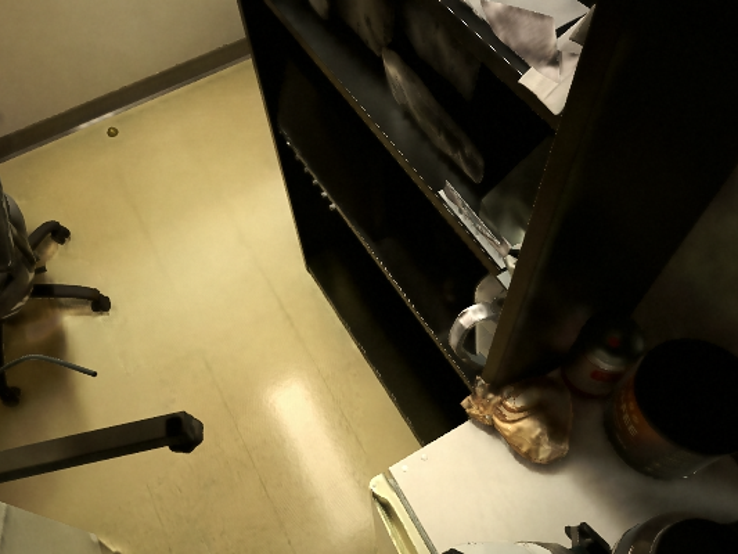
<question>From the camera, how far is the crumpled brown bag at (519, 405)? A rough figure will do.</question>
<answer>approximately 96 cm</answer>
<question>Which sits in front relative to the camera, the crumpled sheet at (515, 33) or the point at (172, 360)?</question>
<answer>the crumpled sheet at (515, 33)</answer>
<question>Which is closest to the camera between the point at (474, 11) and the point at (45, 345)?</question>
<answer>the point at (474, 11)</answer>
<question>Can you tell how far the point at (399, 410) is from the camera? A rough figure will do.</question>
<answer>approximately 186 cm</answer>
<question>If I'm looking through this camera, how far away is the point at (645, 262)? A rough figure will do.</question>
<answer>approximately 90 cm</answer>
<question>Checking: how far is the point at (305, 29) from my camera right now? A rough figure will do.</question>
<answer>approximately 106 cm</answer>
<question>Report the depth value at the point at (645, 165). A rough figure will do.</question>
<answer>approximately 61 cm</answer>
